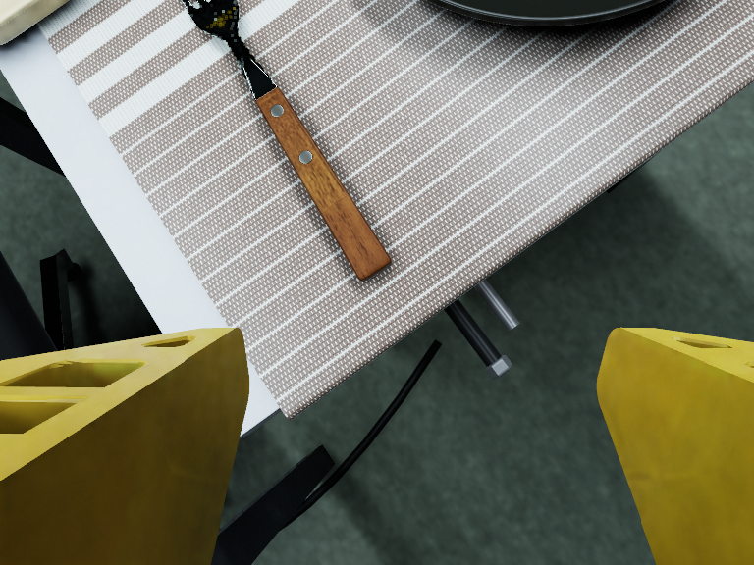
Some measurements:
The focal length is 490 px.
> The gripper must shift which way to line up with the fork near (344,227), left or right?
Left
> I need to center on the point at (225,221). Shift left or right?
Left
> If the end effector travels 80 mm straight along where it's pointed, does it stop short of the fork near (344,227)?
Yep
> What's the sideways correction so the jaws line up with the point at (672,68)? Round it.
12 cm right
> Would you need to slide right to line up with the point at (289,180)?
Nope
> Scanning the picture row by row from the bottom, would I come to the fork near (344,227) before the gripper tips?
Nope
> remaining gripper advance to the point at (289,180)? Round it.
16 cm
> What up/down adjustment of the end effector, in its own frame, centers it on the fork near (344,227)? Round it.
3 cm down
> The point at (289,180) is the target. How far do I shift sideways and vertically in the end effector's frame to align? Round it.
5 cm left; 2 cm down
